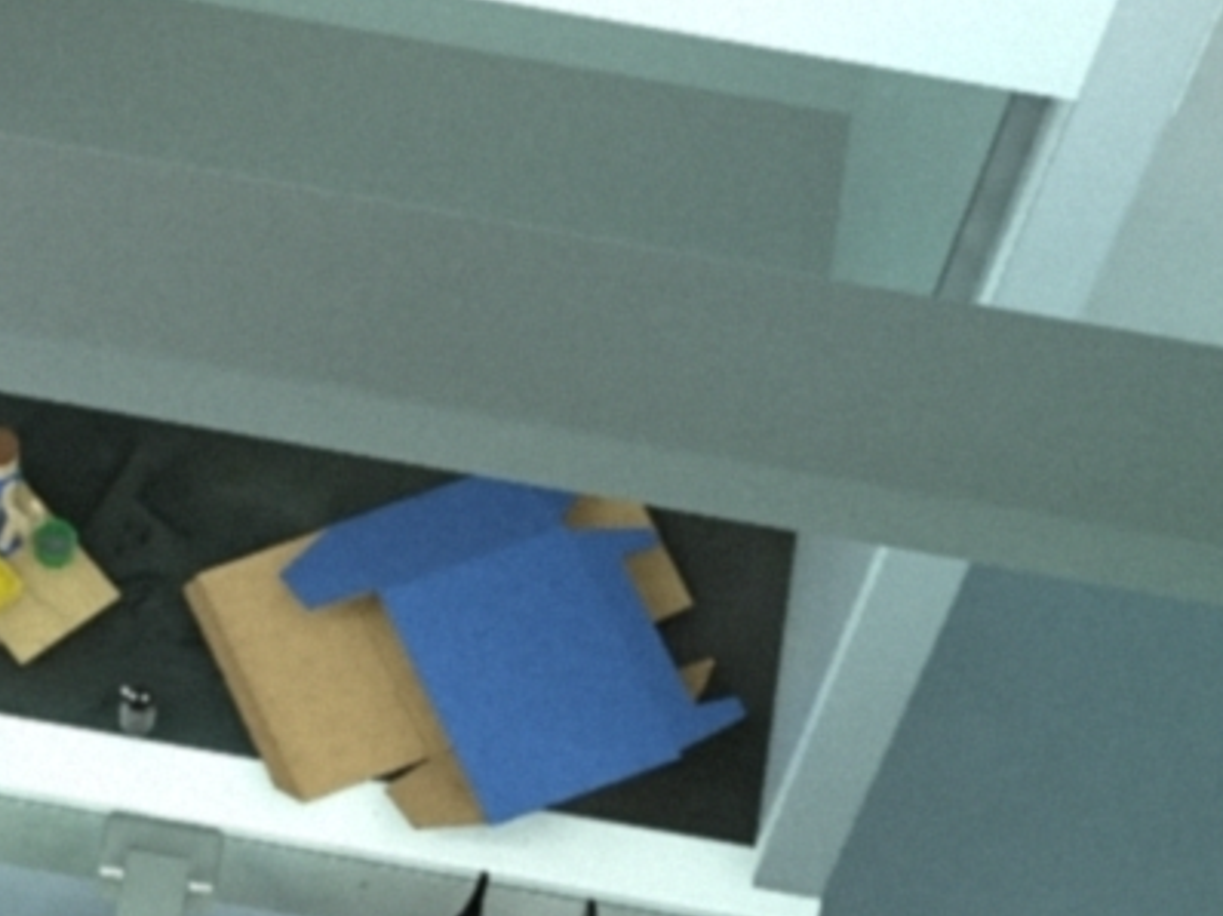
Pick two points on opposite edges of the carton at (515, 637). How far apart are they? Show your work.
Actual span ≈ 40.4 cm
Opposite edges: (252, 734), (678, 578)
Apparent span = √((678 − 252)² + (734 − 578)²) = 454 px
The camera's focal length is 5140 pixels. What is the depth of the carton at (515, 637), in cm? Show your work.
Depth = focal length × actual span ÷ apparent span = 5140 × 40.4 ÷ 454 = 457.4 cm
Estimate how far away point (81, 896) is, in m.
4.606
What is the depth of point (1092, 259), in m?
3.374
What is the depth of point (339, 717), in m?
4.428
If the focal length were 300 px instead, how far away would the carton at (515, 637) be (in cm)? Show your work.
Depth = focal length × actual span ÷ apparent span = 300 × 40.4 ÷ 454 = 26.7 cm
